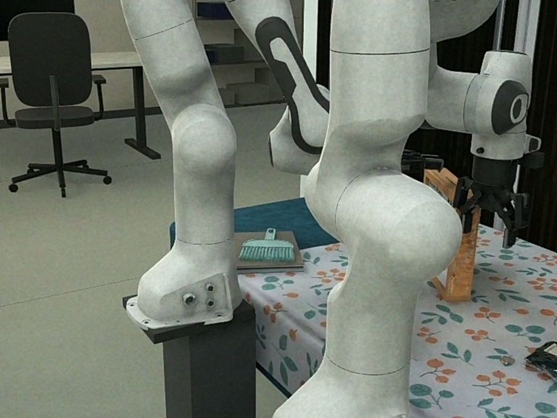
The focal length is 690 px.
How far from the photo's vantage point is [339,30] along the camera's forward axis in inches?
29.04

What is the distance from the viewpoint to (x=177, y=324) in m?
1.240

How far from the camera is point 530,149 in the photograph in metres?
1.209

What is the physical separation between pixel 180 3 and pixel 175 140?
0.224 meters

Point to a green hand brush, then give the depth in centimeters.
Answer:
[274, 252], 154.6 centimeters

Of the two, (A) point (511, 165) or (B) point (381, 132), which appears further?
(A) point (511, 165)

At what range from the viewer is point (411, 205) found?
0.724 m

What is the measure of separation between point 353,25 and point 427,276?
278 mm

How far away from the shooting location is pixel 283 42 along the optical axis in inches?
46.84

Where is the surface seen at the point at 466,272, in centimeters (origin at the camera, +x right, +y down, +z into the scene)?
(37.2, 12.5, 136.2)

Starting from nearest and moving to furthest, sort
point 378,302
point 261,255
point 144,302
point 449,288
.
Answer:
1. point 378,302
2. point 144,302
3. point 449,288
4. point 261,255

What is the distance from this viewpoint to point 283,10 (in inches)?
47.26

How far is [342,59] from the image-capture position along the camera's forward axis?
742 millimetres

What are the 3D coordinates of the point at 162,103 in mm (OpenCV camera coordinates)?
(-208, -189, 1231)

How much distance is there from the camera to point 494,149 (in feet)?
3.826

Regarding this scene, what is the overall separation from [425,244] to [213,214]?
1.924 ft

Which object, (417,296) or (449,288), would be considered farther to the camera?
(449,288)

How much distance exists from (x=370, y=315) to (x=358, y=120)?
232 mm
